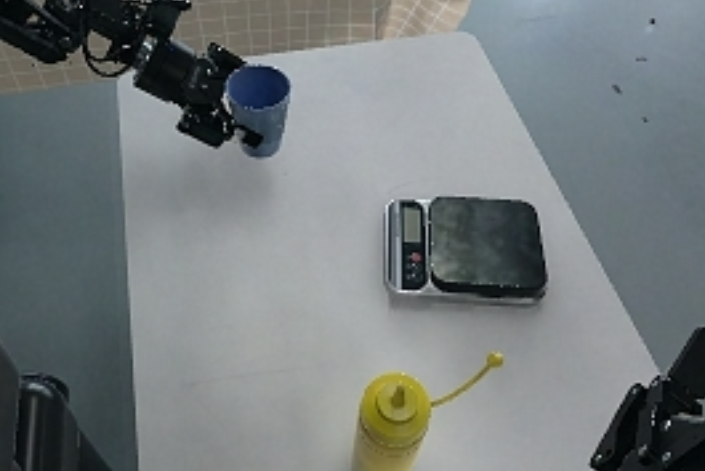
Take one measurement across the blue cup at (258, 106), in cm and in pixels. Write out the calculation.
Real size ≈ 12.3 cm
Edges: (258, 64), (258, 159)
Size in the image = 159 - 64 = 95 px
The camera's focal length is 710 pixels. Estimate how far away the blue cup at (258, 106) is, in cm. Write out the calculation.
Distance from the camera = focal length × real size / size in the image = 710 × 12.3 / 95 = 91.9 cm
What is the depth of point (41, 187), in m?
1.935
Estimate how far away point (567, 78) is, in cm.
227.3
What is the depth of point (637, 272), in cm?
181.3
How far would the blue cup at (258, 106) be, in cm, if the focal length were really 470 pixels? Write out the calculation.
Distance from the camera = focal length × real size / size in the image = 470 × 12.3 / 95 = 60.9 cm
